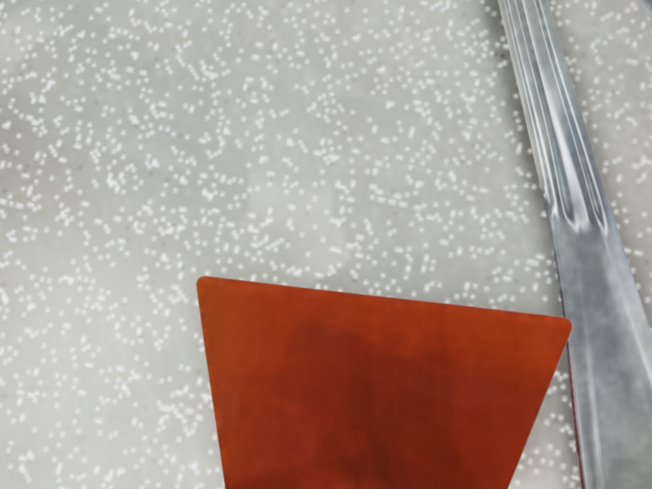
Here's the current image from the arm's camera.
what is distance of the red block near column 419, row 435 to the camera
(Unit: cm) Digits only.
10.6
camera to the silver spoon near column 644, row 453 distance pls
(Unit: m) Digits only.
0.140
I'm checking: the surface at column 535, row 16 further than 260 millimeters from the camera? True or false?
false
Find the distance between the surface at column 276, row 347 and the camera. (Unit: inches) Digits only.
4.3
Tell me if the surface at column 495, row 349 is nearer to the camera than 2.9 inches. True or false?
false
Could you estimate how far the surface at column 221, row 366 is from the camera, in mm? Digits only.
110
